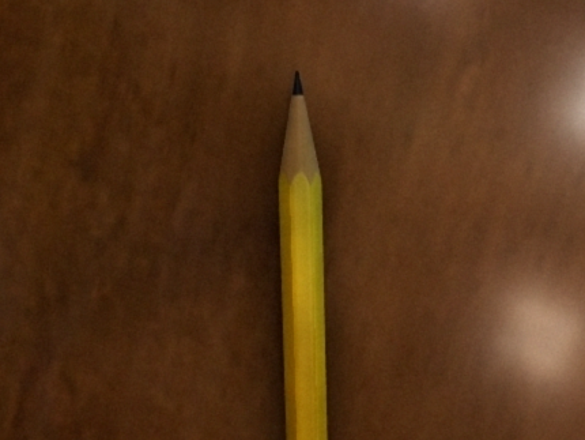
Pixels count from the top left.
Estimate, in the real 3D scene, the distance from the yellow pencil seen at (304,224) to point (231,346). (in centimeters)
3cm
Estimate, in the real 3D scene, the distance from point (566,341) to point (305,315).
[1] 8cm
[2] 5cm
[2] 5cm
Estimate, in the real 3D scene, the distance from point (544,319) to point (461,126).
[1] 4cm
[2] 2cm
[1] 4cm
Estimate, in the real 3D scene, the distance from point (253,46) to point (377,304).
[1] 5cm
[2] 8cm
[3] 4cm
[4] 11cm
[1] 5cm
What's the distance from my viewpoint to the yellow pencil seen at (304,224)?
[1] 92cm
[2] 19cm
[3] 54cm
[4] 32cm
[2] 19cm
